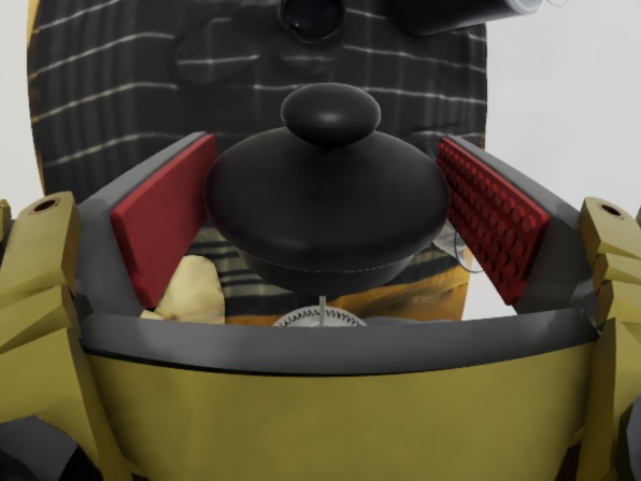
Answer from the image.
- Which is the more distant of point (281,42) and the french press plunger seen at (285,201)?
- point (281,42)
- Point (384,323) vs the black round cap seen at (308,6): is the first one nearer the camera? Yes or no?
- no
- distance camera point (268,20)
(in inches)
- 9 inches
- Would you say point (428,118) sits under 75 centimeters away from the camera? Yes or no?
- yes
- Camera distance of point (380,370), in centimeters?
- 2 centimeters
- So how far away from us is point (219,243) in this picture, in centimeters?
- 29 centimeters
